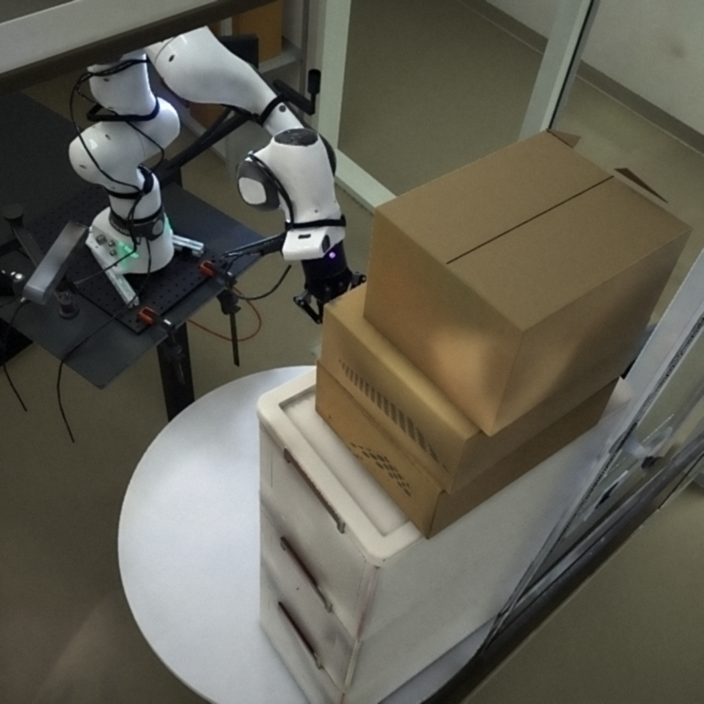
**Where along the depth axis is the spot at pixel <644, 388>, counting from the camera (metres)? Tell me briefly.**
About 1.59 m from the camera.

**Where along the depth axis is the brown cardboard box at <548, 299>, counting from the camera (metres)? Tell me briefly.**
About 0.76 m from the camera.

**Where along the depth axis is the cabinet tier at <277, 559>, counting from the camera (metres)? Tell me briefly.**
About 1.39 m from the camera.

**Where along the depth axis is the spot at pixel <228, 232>, counting from the camera (metres)? Tell me briefly.**
About 2.10 m from the camera.

**Where along the depth axis is the spot at pixel <165, 573>, counting from the camera (metres)? Tell me briefly.**
About 1.80 m from the camera.

**Where along the depth axis is the spot at pixel <330, 670>, counting from the camera (metres)? Tell me briefly.**
About 1.42 m from the camera.

**Please report the distance between the lens and the spot at pixel <408, 416>. Use metres. Tell me briefly.**
It's about 0.92 m away.

